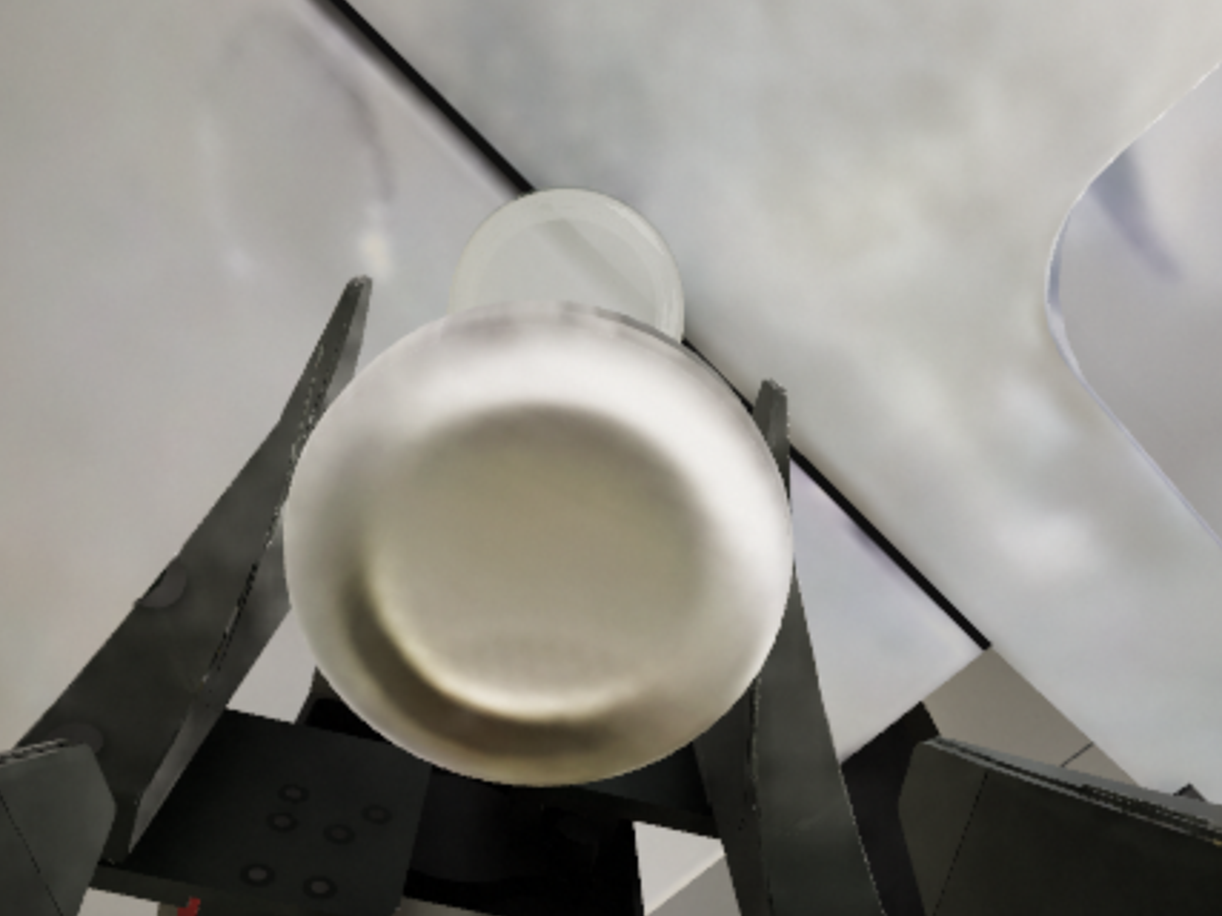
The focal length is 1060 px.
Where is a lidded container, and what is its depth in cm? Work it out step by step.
Location: (613, 536)
Edge pixels: (363, 369), (714, 720)
Span in pixels = sqrt((714 - 363)**2 + (720 - 369)**2) = 496 px
Actual span ~ 6.3 cm
Depth = focal length * actual span / span in pixels = 1060 * 6.3 / 496 = 13.5 cm
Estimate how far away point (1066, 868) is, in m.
0.080
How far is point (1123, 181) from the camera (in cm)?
47.3
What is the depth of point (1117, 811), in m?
0.073
